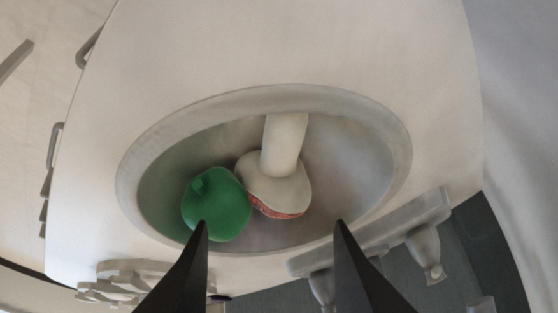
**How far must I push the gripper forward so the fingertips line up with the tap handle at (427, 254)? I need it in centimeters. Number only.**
0.7

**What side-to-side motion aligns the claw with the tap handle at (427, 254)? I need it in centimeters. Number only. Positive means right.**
11.8

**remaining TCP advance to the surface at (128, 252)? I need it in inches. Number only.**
0.9

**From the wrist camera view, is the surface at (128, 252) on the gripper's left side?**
yes

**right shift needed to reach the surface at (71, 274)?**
no

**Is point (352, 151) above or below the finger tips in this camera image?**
above

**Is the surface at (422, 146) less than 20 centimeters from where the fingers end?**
yes

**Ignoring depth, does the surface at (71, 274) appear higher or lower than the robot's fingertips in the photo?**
lower

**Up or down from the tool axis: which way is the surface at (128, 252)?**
down

